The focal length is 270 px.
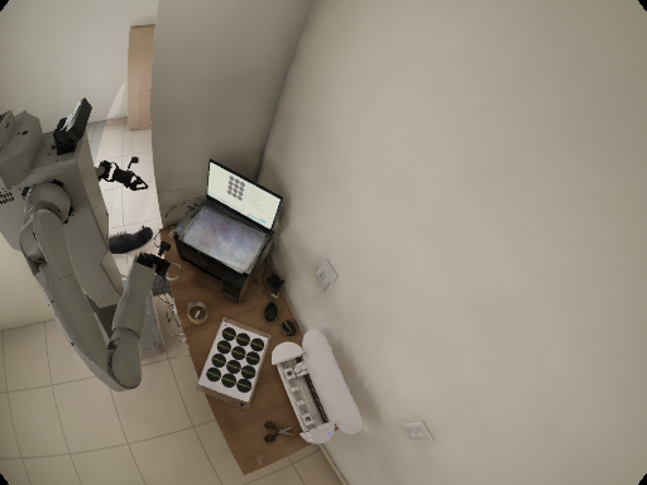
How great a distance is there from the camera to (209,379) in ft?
3.052

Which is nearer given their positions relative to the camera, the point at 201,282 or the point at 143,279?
the point at 143,279

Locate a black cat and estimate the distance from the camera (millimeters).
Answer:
(138, 238), 1798 millimeters

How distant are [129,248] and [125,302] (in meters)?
1.420

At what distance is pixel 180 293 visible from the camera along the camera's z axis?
1.096 m

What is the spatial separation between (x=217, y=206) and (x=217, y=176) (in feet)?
0.573

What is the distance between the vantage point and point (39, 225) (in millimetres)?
406

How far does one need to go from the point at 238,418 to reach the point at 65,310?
29.46 inches

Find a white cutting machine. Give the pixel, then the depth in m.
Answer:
(316,397), 0.989 m

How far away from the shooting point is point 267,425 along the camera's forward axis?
0.903 m

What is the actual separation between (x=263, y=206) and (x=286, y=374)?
2.296 ft

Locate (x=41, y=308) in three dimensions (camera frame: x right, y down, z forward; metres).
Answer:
(-1.909, 0.448, 1.098)

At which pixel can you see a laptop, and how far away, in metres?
(223, 179), 1.092 metres

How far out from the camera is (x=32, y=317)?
1089 mm

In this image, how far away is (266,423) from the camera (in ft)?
2.950

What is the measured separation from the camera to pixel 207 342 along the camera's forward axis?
3.350 ft

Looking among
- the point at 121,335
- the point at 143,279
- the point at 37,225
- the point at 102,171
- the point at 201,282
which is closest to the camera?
the point at 37,225

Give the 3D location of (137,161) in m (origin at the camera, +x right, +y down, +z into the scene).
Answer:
(-0.804, -0.352, 0.955)

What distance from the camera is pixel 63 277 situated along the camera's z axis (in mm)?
449

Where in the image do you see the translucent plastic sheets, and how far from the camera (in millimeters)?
(225, 243), 1107 millimeters

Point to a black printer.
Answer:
(200,259)

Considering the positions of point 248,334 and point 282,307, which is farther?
point 282,307
